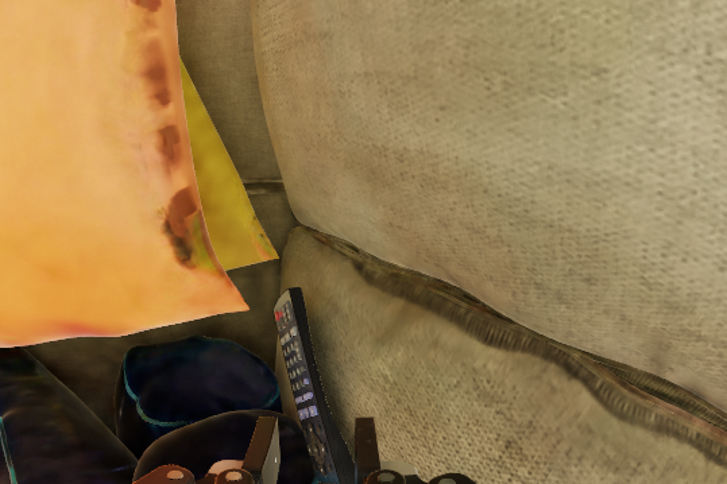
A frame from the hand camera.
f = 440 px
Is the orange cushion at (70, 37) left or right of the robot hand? Left
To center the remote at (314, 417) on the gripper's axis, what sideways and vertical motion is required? 0.7 centimetres to the left / 5.0 centimetres down
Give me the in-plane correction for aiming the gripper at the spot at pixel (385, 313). 4.0 centimetres to the right / 2.0 centimetres up
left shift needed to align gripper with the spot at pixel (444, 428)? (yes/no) No
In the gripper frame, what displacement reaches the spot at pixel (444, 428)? 6.5 centimetres to the right / 2.6 centimetres down / 5.1 centimetres forward
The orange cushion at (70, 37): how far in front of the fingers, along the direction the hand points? 1.1 centimetres
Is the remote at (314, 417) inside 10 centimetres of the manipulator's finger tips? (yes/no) No
